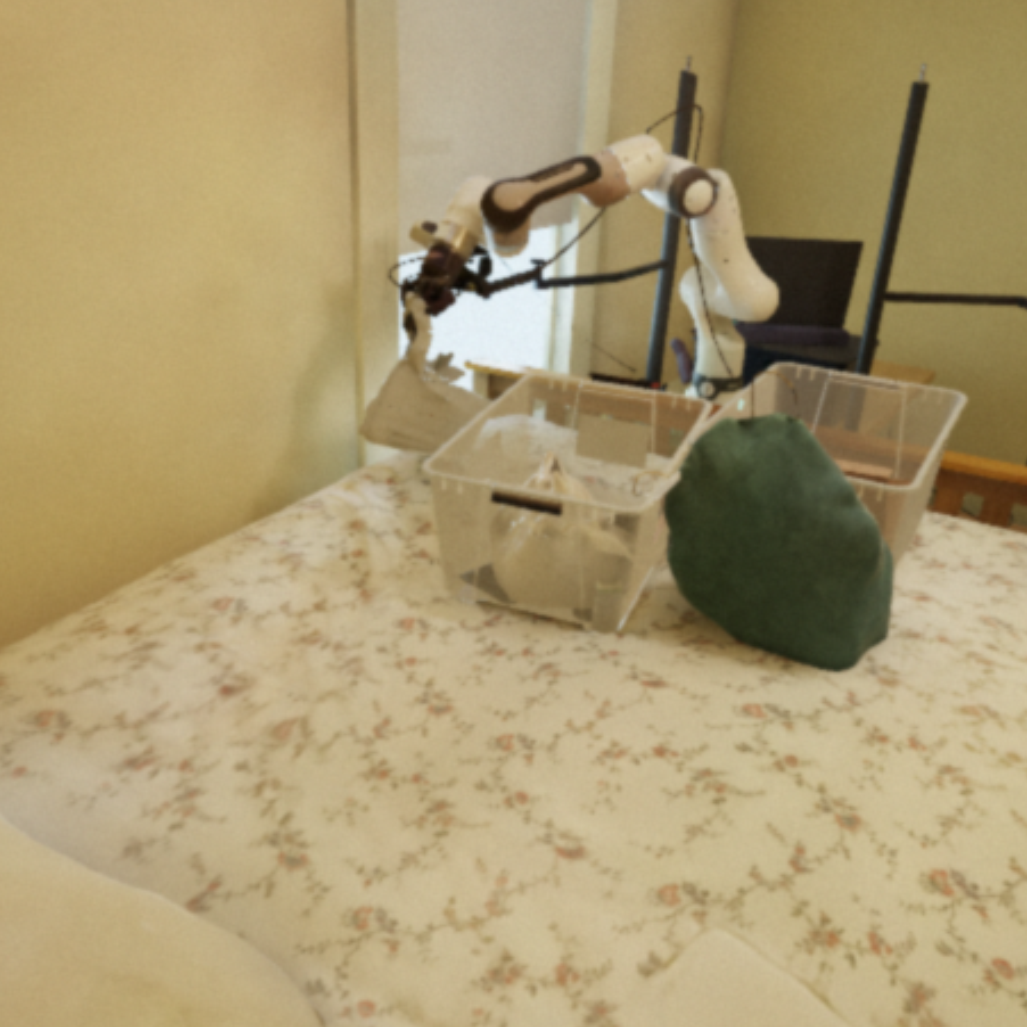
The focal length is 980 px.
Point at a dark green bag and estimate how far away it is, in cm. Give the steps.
Position in the image: (798, 588)
Opposite edges: (692, 447), (862, 655)
Span in the image = √((862 − 692)² + (655 − 447)²) = 269 px
Real span ≈ 40.7 cm
Distance = focal length × real span / span in the image = 980 × 40.7 / 269 = 148.3 cm
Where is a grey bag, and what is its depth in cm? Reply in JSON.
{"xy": [395, 415], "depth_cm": 194.3}
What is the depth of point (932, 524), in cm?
200.8
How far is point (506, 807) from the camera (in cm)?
121.9
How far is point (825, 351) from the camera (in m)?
2.58
